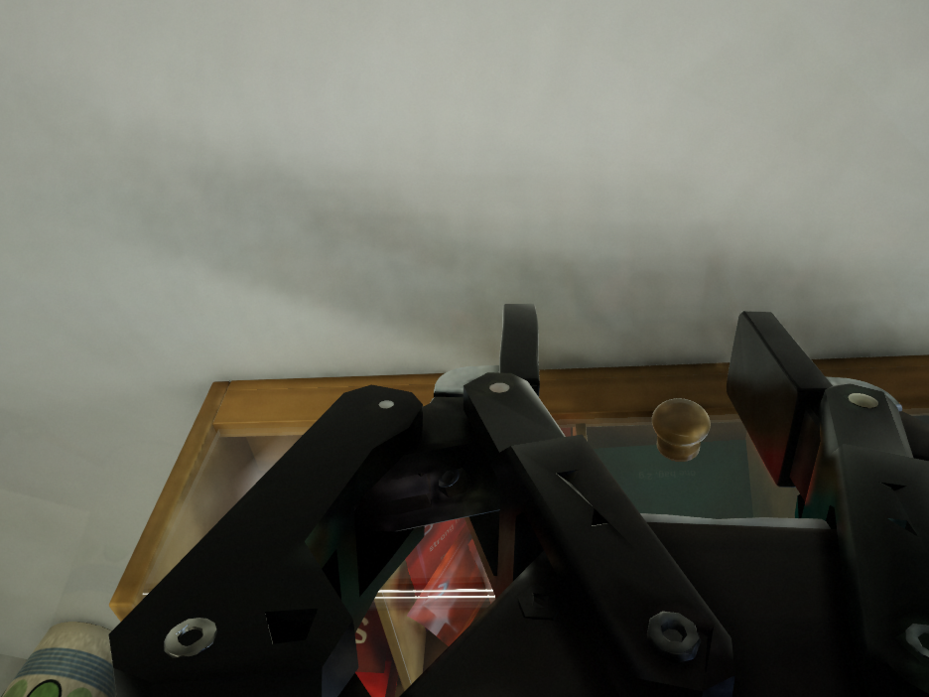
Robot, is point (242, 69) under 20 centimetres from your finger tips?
yes
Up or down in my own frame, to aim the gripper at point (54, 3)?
up
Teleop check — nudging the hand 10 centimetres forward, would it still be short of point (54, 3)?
no
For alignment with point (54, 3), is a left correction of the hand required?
yes
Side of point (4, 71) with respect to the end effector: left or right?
left
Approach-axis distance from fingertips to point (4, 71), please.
72 millimetres
